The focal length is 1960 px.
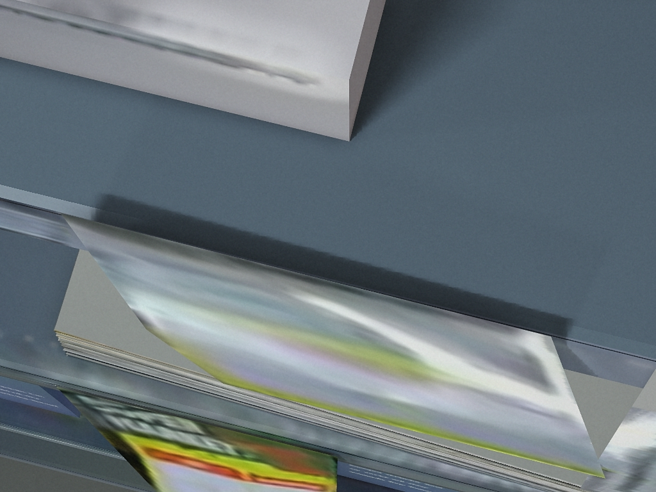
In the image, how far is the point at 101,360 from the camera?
2.589 feet

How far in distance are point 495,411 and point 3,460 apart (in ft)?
4.141

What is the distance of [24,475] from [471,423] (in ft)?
4.078

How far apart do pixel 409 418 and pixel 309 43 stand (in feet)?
0.431

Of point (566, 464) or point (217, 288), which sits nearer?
point (217, 288)

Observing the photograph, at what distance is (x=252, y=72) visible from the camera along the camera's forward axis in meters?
0.381

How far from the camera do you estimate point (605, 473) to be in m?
0.487

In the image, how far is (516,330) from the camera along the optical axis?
0.399 meters

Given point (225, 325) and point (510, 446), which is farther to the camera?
point (510, 446)

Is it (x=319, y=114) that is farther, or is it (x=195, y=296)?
(x=195, y=296)

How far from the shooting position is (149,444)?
82.3cm

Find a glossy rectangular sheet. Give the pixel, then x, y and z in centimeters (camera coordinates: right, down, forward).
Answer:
(491, 372), at (3.6, 2.8, 42.7)

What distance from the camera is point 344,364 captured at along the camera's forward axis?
447 mm

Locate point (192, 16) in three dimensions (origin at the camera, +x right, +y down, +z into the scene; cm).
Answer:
(-2.6, -4.4, 37.2)

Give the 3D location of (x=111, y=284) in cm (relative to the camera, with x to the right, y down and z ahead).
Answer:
(-8.5, 1.5, 76.5)

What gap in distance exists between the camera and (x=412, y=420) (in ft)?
1.555

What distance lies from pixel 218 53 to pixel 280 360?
0.105 metres

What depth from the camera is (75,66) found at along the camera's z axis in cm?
41.1
